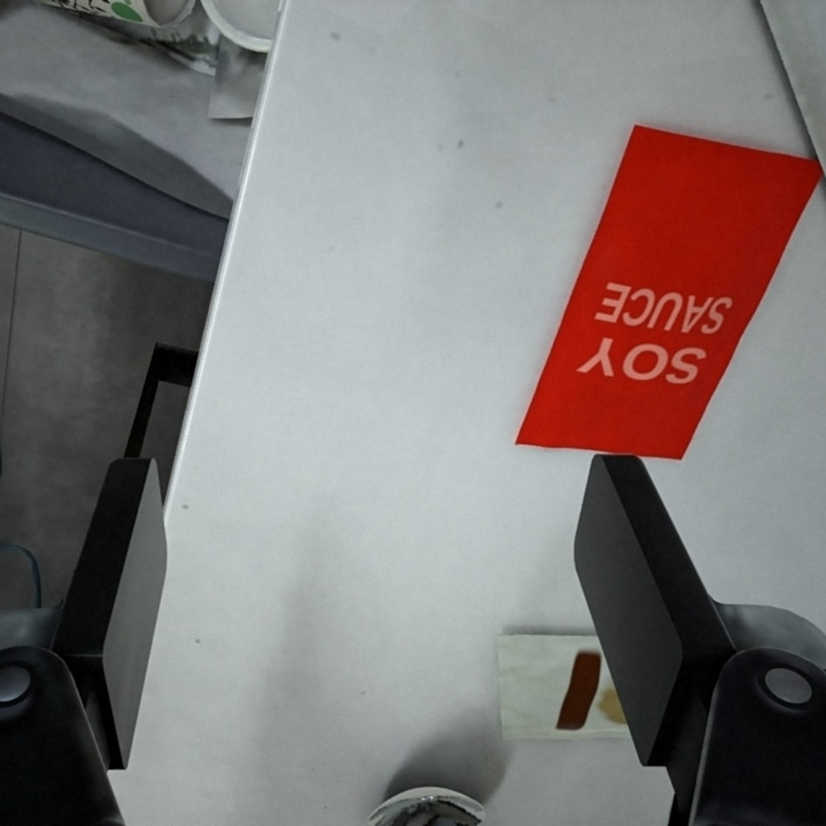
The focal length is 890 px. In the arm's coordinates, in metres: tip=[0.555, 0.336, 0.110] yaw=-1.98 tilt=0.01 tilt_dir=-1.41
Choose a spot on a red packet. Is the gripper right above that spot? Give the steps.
Red packet: at (668, 196)
Where the gripper would land: (347, 246)
Offset right in the picture ~ 0.073 m
Offset up in the picture ~ 0.013 m
Picture right, in the arm's axes = (cos(yaw), sin(yaw)) = (cos(-1.98), sin(-1.98)) = (-0.398, -0.917)
Picture up, in the arm's axes = (-sin(yaw), cos(yaw)) = (0.917, -0.398)
Move = offset right * picture right + offset up * picture up = 0.073 * (-0.398, -0.917) + 0.013 * (0.917, -0.398) = (-0.017, -0.072) m
Goal = tip + move = (0.555, 0.336) + (-0.017, -0.072) = (0.538, 0.264) m
Distance to move = sqrt((-0.017)**2 + (-0.072)**2) = 0.074 m
Lined up (within 0.02 m)? 0.074 >= 0.02, so no
